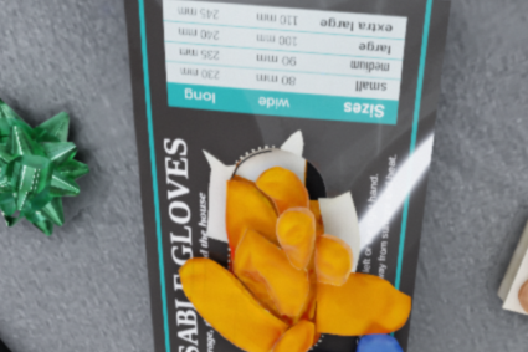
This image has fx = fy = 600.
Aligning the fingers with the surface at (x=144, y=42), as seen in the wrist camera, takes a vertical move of 0.8 inches up.
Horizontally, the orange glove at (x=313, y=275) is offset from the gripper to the left.
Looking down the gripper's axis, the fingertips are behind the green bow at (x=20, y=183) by 8.4 inches.
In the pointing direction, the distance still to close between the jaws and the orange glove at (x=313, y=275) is 6.4 inches.
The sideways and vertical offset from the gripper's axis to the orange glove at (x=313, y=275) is 0.6 inches to the left and 3.0 inches down.
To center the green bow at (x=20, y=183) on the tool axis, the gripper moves 6.6 inches to the left and 2.0 inches down.
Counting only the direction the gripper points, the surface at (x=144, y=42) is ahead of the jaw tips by 7.2 inches.
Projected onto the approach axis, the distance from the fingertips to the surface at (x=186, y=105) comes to 7.0 inches.
